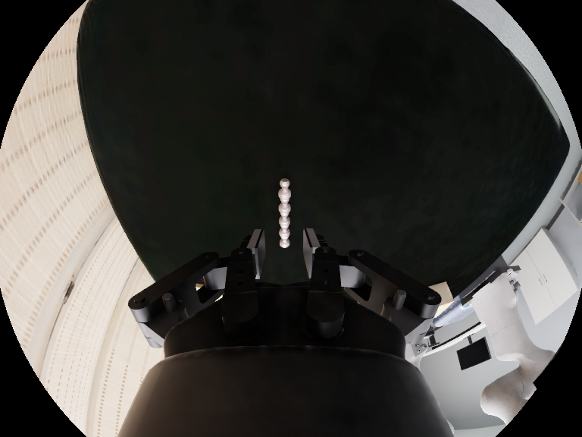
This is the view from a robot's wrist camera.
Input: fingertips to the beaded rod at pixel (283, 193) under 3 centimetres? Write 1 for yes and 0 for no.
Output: 0
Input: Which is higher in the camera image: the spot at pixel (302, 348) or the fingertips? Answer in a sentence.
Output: In the camera image, the fingertips appear higher than the spot at pixel (302, 348).
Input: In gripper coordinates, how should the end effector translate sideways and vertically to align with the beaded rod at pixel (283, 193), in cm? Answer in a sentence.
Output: Go 0.1 centimetres left and 3.4 centimetres up.
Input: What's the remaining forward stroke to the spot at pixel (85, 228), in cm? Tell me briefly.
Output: Looks like 10.8 centimetres.
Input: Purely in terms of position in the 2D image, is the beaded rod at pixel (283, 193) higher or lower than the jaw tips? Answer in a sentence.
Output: The beaded rod at pixel (283, 193) is higher in the 2D image.
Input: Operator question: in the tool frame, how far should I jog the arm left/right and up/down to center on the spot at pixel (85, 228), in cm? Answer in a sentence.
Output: It's 38.7 centimetres left and 3.0 centimetres down in the gripper's frame.
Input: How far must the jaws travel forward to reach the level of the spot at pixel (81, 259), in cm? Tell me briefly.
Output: Approx. 7.6 centimetres.
